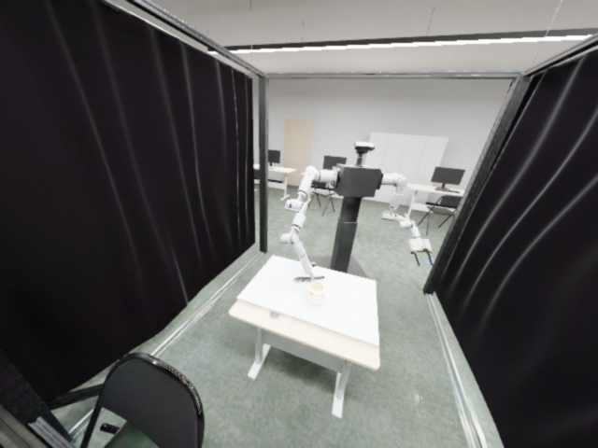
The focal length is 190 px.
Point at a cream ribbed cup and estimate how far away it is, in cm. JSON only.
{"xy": [315, 297], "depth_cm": 110.7}
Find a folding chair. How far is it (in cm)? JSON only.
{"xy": [154, 405], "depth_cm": 64.1}
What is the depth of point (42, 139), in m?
0.845
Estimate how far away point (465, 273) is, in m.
1.642
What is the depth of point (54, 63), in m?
0.838
